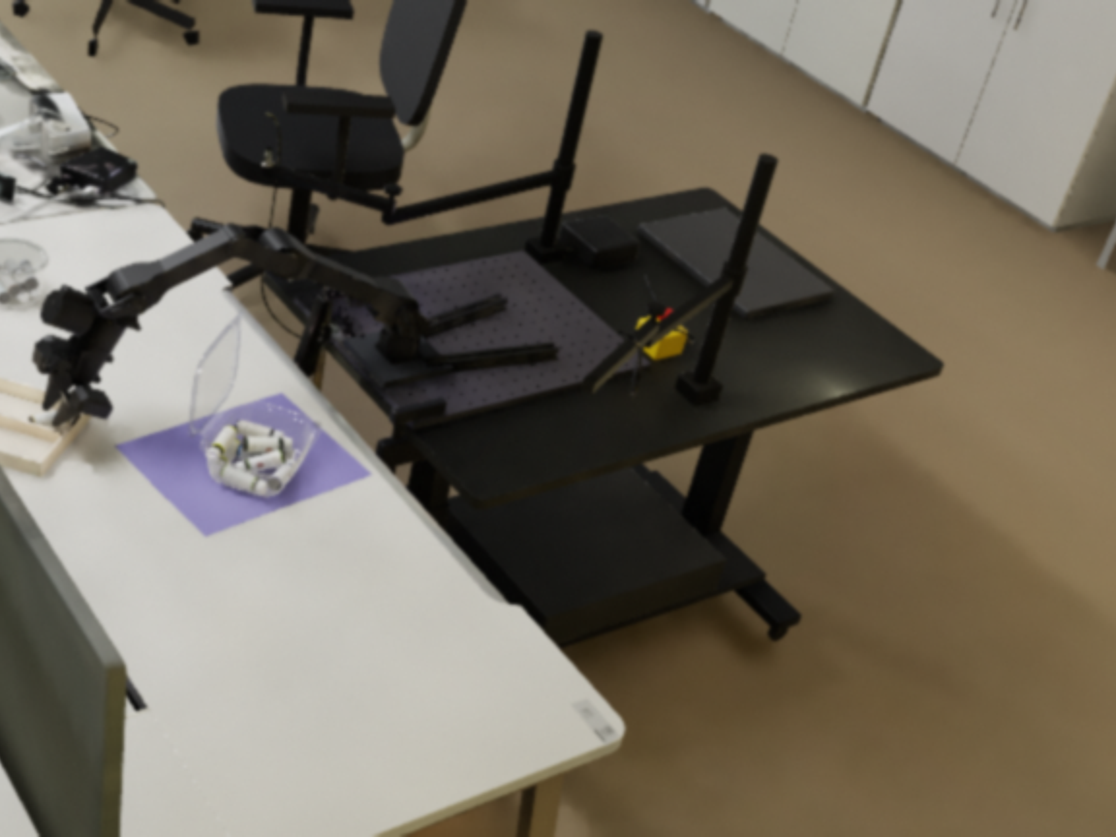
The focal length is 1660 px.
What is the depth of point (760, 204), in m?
2.798
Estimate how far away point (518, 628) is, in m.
2.467
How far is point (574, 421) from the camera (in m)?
2.903
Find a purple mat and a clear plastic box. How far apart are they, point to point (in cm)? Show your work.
Purple mat: at (185, 485), depth ≈ 261.2 cm
Clear plastic box: at (206, 400), depth ≈ 261.8 cm
Difference in the image plane ≈ 13.8 cm
Depth difference = 261.8 − 261.2 = 0.6 cm
Straight-line distance = √(difference in the image plane² + depth difference²) = √(13.8² + 0.6²) = 13.8 cm
